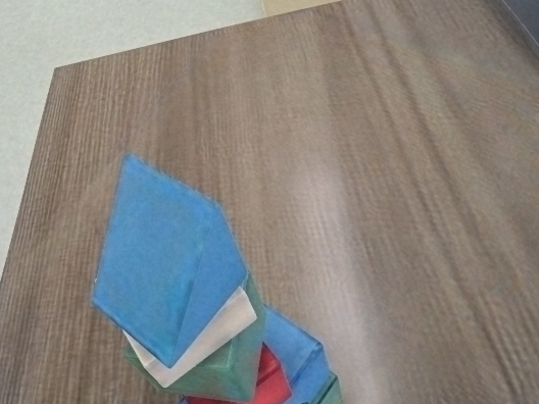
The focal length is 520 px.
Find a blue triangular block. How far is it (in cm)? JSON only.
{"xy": [159, 251], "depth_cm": 11.4}
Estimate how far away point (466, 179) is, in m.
0.329
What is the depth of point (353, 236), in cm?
32.0
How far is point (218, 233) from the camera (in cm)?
10.9
